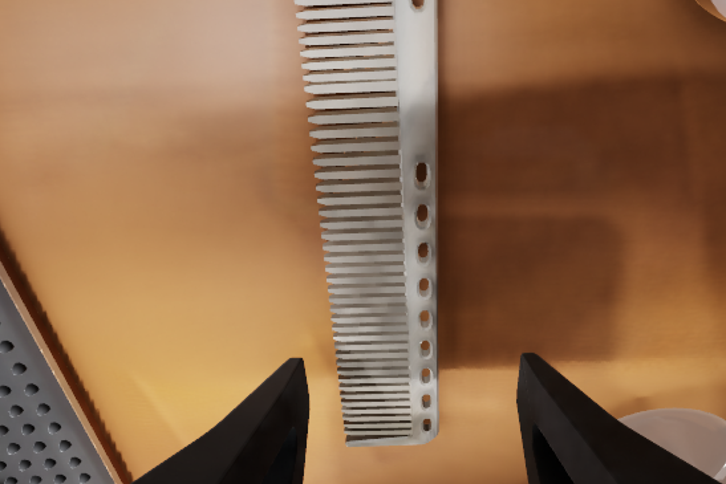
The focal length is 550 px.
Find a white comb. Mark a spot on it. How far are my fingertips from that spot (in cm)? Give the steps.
Where the fingertips would meet: at (412, 377), depth ≈ 12.0 cm
White comb: at (393, 326), depth ≈ 14.3 cm
Ahead = object depth - fingertip depth = 14.3 - 12.0 = 2.3 cm
Right of the fingertips ≈ -0.4 cm
Down from the fingertips ≈ -0.9 cm
Total distance = sqrt(ahead^2 + right^2 + down^2) = sqrt(2.3^2 + (-0.4)^2 + (-0.9)^2) = 2.5 cm
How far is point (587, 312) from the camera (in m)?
0.145
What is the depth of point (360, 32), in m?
0.106
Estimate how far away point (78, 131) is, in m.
0.118
